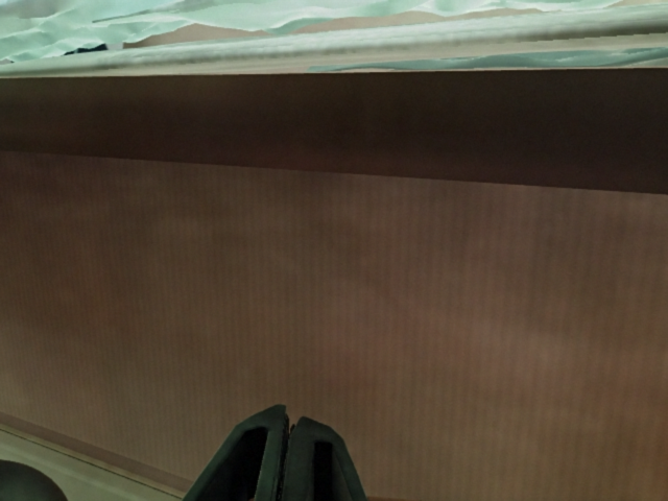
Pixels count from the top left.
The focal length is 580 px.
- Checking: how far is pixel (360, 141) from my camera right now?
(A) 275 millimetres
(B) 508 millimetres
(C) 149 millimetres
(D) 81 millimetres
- D
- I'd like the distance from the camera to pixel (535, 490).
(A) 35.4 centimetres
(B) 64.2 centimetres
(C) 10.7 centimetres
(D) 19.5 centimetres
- D
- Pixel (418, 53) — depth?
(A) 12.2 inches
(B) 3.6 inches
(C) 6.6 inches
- B
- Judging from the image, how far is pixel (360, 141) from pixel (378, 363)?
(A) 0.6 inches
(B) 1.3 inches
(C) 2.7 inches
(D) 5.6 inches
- D
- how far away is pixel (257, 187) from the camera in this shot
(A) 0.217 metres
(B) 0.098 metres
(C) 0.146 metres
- A
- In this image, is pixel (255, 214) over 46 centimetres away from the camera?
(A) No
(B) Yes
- A
